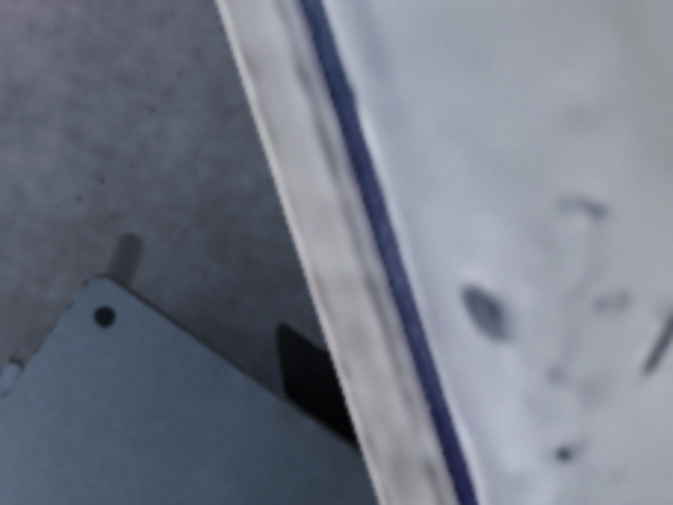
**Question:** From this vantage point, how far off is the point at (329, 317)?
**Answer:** Approximately 29.8 centimetres.

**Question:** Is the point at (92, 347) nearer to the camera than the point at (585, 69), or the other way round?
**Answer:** The point at (585, 69) is nearer the lens.

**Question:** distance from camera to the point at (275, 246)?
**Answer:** 120.1 centimetres or so.

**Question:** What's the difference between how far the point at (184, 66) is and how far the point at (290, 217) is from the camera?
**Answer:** By about 87.3 centimetres.

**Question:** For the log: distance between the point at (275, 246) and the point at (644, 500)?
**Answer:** roughly 90.3 centimetres

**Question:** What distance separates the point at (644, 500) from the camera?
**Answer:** About 30.6 centimetres from the camera.

